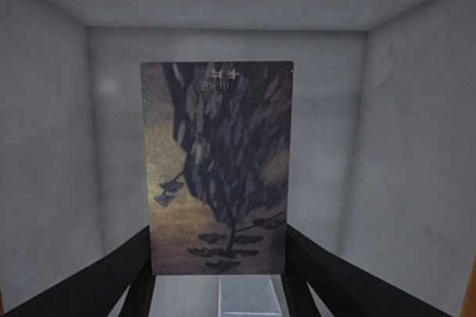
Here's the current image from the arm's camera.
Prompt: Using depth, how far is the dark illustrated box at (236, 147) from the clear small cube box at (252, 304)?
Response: About 14.4 centimetres.

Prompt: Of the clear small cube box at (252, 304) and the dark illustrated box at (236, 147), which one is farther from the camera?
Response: The clear small cube box.

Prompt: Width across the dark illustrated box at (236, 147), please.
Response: About 5.3 centimetres.

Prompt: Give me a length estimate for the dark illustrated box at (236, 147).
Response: About 8.1 centimetres.

